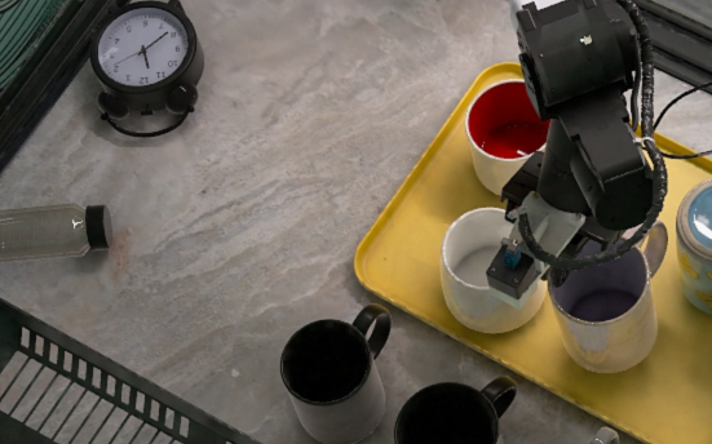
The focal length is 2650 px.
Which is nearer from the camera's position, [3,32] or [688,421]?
[688,421]

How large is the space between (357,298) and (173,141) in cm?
24.8

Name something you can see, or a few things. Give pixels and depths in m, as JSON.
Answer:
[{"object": "translucent container", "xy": [17, 236], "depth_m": 2.433}, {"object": "round clock", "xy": [146, 54], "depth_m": 2.504}, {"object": "black mug", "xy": [340, 408], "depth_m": 2.267}]

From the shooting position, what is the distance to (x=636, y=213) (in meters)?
2.065

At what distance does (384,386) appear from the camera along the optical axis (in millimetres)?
2364

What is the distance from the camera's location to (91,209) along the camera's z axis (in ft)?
8.004

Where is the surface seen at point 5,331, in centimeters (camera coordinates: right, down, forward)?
(-27.3, 8.5, 206.6)

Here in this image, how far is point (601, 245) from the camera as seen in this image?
2.146 meters

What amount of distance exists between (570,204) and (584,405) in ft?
0.788

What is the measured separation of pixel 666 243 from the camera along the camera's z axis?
2.297m

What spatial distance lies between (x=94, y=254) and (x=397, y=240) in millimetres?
284

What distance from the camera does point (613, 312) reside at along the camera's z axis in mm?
2315

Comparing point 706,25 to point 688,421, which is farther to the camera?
point 706,25

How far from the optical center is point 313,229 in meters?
2.444

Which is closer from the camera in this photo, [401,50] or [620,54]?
[620,54]

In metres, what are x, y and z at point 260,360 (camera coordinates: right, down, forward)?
(-0.086, 0.126, 2.392)

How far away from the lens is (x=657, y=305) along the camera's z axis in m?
2.358

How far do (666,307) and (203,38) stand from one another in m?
0.532
